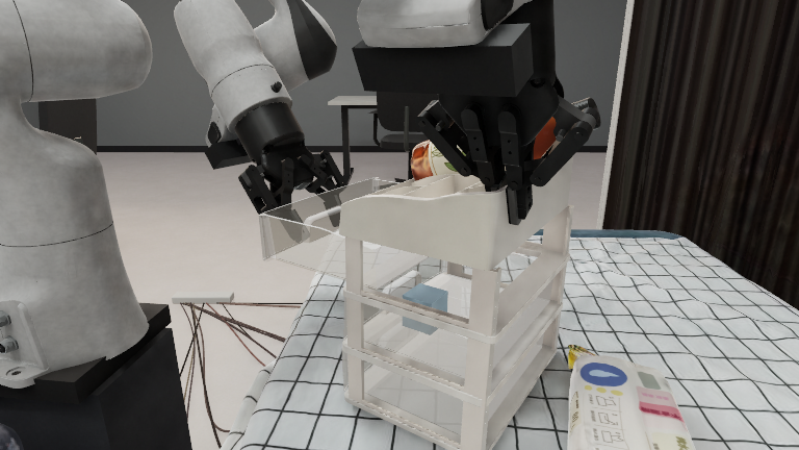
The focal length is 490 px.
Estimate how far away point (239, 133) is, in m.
0.598
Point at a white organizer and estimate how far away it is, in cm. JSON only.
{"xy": [470, 350], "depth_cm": 40.2}
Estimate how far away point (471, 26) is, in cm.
21.3
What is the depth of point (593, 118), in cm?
30.7
